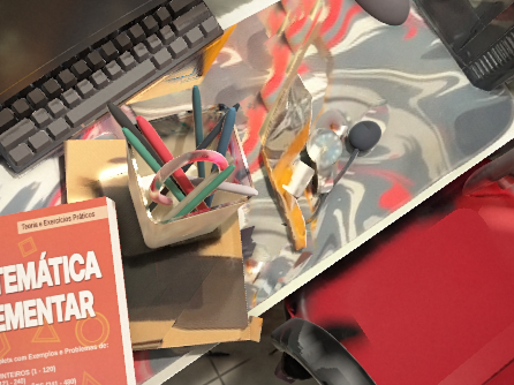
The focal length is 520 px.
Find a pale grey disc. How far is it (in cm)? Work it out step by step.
Position in the image: (326, 144)
Edge pixels: (324, 128), (324, 193)
Apparent size = 193 − 128 = 65 px
Physical size ≈ 7.6 cm
Depth = focal length × physical size / apparent size = 520 × 7.6 / 65 = 60.8 cm
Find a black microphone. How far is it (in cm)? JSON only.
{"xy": [358, 134], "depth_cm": 61.0}
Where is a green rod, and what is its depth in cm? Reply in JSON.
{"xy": [226, 173], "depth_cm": 46.7}
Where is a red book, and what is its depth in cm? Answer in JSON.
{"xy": [22, 357], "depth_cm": 49.1}
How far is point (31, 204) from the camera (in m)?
0.561
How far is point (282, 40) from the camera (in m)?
0.645
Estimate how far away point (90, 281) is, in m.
0.490
